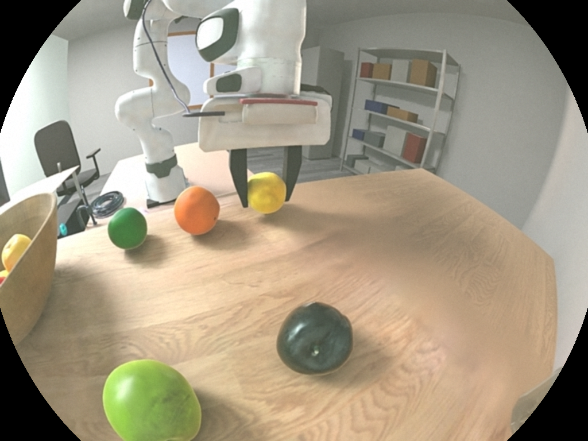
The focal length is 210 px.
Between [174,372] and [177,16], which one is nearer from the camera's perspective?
[174,372]

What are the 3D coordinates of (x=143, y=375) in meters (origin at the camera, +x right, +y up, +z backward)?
(-0.097, -0.100, -0.085)

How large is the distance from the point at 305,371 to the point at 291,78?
306mm

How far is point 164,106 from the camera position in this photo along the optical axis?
0.488 m

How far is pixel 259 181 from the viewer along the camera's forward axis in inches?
12.54

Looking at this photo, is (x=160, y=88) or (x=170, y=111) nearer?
(x=160, y=88)

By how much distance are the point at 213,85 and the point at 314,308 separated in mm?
254

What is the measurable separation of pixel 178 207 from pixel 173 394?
23.5cm

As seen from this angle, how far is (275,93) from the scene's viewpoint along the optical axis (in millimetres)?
224

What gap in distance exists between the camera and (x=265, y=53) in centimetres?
19.2

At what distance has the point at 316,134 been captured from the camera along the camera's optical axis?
30.5 centimetres

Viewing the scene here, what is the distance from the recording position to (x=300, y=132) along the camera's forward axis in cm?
29.4

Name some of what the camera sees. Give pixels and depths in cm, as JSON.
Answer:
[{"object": "bright green fruit", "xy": [155, 390], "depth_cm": 8.1}, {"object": "dark round fruit", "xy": [316, 326], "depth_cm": 14.1}, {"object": "green lime", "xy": [128, 235], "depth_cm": 23.0}, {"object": "orange fruit", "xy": [189, 215], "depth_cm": 26.5}, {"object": "yellow lemon", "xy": [265, 196], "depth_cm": 31.3}]

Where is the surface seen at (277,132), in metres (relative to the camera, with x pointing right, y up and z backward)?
(-0.023, 0.124, -0.280)

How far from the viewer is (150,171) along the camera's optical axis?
57.3cm

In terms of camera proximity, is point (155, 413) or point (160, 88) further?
point (160, 88)

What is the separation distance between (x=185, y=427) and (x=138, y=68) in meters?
0.748

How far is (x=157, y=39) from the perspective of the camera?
348 mm
